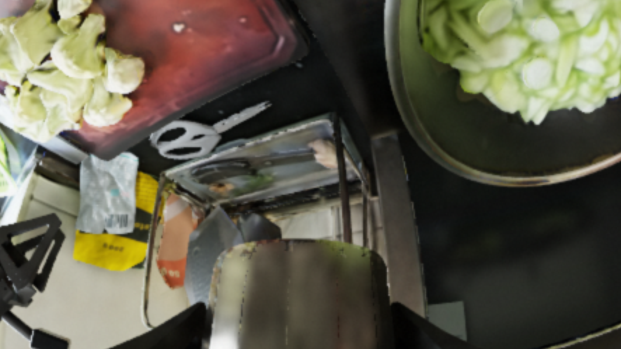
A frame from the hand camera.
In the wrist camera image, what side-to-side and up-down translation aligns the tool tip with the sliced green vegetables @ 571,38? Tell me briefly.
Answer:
Go 218 millimetres to the right and 159 millimetres up.
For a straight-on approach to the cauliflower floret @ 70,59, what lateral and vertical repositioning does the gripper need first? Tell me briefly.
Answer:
Slide 194 millimetres to the left and 133 millimetres up.
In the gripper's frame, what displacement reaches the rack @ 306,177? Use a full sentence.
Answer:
It's 10 millimetres to the right, 56 millimetres down and 395 millimetres forward in the gripper's frame.
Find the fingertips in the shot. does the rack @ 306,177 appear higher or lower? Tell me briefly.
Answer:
In the shot, the rack @ 306,177 appears higher than the fingertips.
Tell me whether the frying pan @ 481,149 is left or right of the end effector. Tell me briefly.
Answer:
My answer: right.
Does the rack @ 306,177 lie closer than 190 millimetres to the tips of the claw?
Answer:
No.
